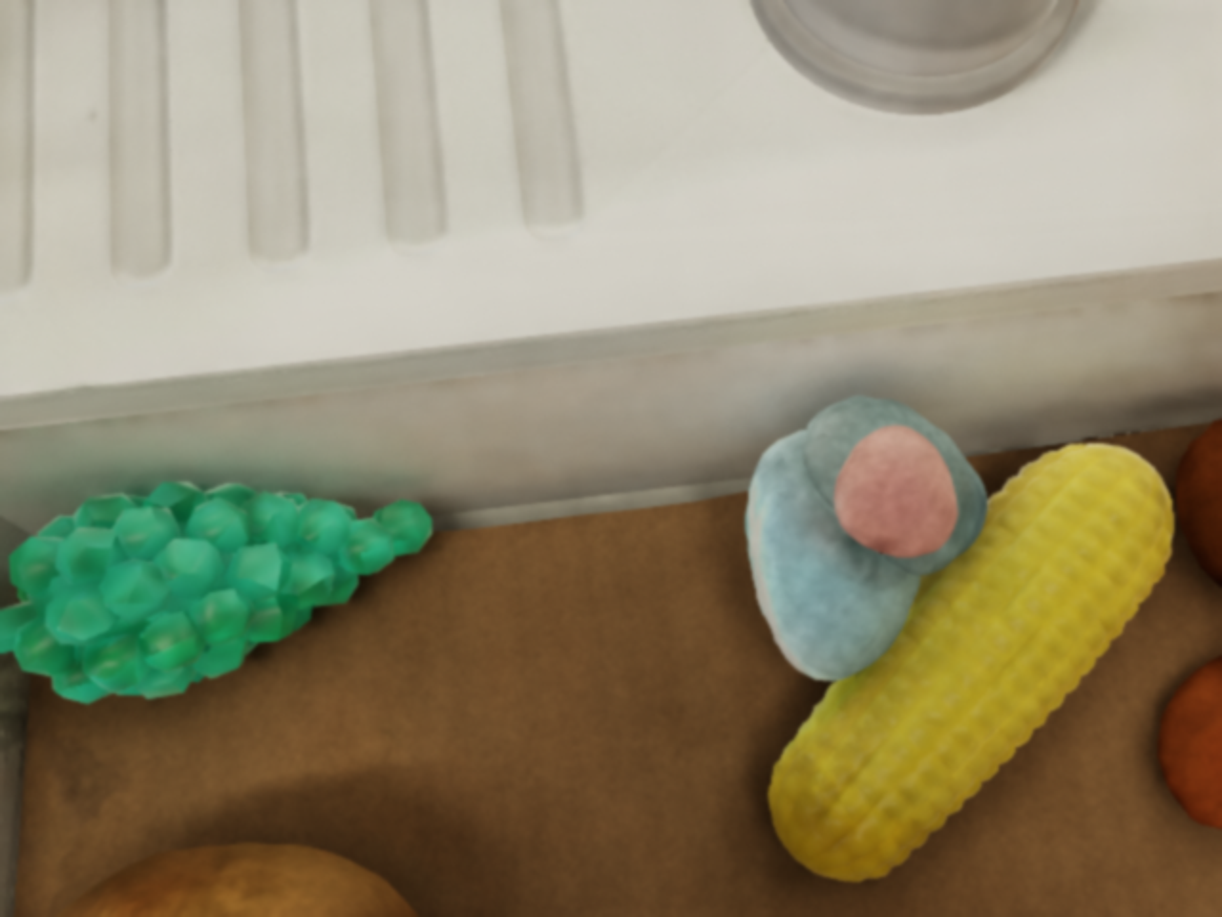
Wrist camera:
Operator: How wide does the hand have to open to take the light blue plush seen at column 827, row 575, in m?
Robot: 0.045 metres
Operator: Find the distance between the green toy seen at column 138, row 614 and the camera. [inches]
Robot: 8.8 inches
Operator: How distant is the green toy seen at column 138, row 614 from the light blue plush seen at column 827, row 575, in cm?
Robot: 11.6 centimetres
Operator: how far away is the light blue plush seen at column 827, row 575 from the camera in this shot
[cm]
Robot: 22.0 centimetres
